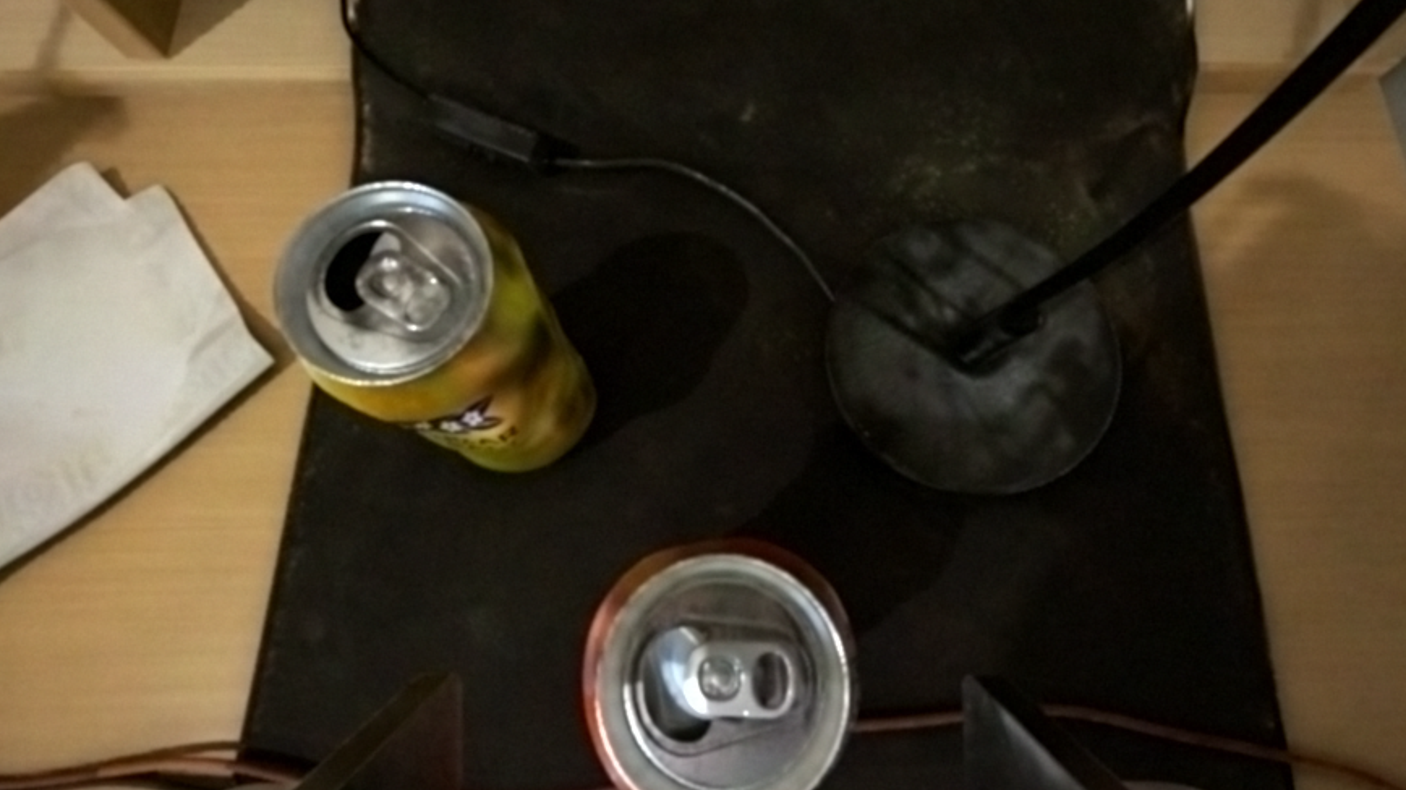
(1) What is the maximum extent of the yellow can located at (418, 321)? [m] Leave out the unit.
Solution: 0.119
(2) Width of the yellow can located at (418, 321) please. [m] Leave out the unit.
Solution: 0.062
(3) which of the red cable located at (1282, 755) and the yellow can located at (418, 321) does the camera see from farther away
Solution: red cable
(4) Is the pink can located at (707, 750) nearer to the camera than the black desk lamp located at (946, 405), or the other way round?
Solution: pink can
